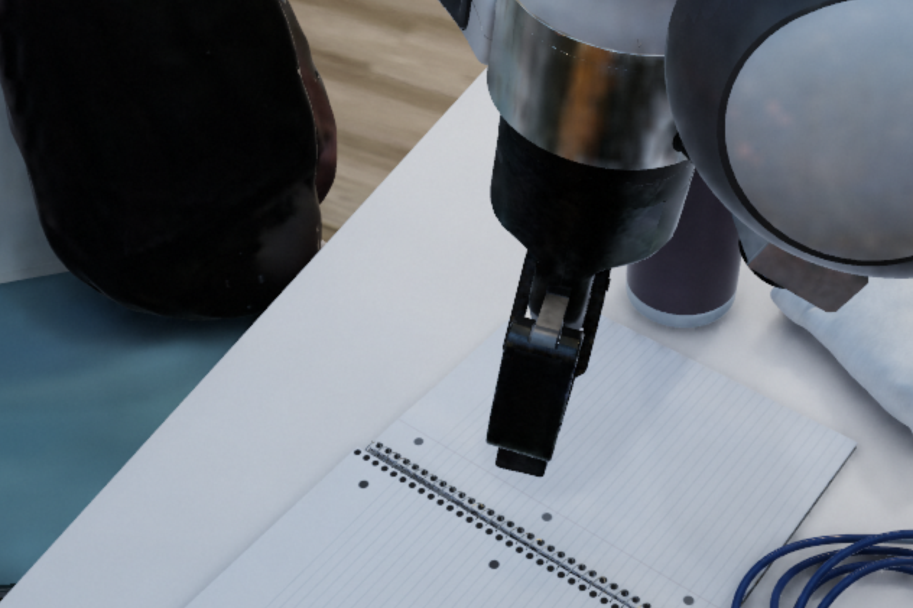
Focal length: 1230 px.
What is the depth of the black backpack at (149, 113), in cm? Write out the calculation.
Actual size ≈ 30.3 cm
Endpoints: (20, 151), (314, 65)
Size in pixels = √((314 − 20)² + (151 − 65)²) = 306 px
Depth = focal length × actual size ÷ size in pixels = 1230 × 30.3 ÷ 306 = 121.8 cm
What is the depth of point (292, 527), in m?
0.793
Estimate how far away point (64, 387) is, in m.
1.259
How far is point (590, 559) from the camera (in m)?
0.779
